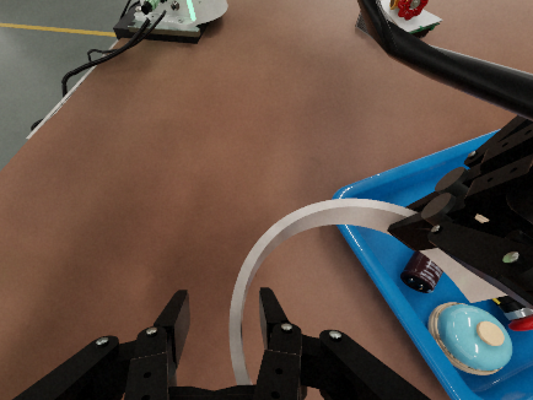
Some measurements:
(1) how do i move the hand so it points straight at the light blue bell near (464,342), left/right and up/down
Answer in inches.
Solution: 8.9in to the right; 3.1in down
(2) How far left or right should I steer the arm to line up with the white semicircular bracket near (324,211), in inches?
Solution: 2.7in to the right
(3) What move in the plane at right angles to the fingers makes the tool tip face the spot at pixel (344,151) head-on, in inches?
Solution: 7.2in to the right; 4.6in up
(4) Is the spot at pixel (108,282) right of the gripper or left of it?
Solution: left
(5) Please report the up or down distance, in the wrist camera image, between the gripper's pointing line and the white semicircular bracket near (324,211). Answer in inches.
Solution: 2.1in up
(6) Along the gripper's forward direction, how far do the fingertips have left to the white semicircular bracket near (324,211), in inches?
Solution: 1.0in
